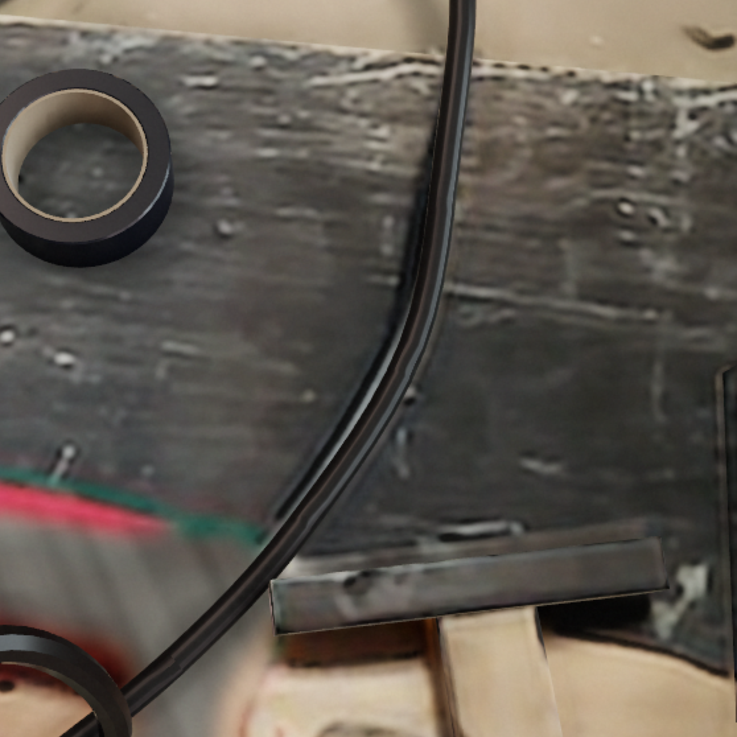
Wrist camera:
how far do I still have to push forward to be even with the black tape roll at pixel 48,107
1. 0.216 meters
2. 0.057 meters
3. 0.421 meters
4. 0.110 meters
Answer: 1.
How far away along the pointing direction is the spot at pixel 618,674 from the gripper fingertips?
1. 0.080 meters
2. 0.124 meters
3. 0.192 meters
Answer: 2.
how far the black power cord located at 215,621 from gripper fingers
1. 0.085 meters
2. 0.170 meters
Answer: 2.
